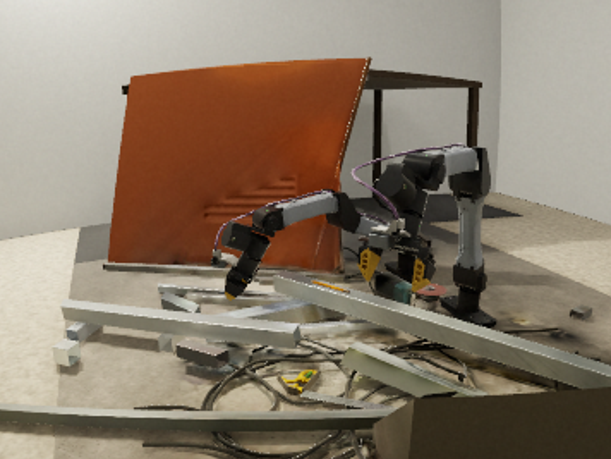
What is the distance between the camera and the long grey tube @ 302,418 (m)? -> Estimated at 0.797 m.
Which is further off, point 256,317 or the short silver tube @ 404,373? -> Point 256,317 is the more distant one.
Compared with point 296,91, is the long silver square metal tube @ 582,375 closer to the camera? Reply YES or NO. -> YES
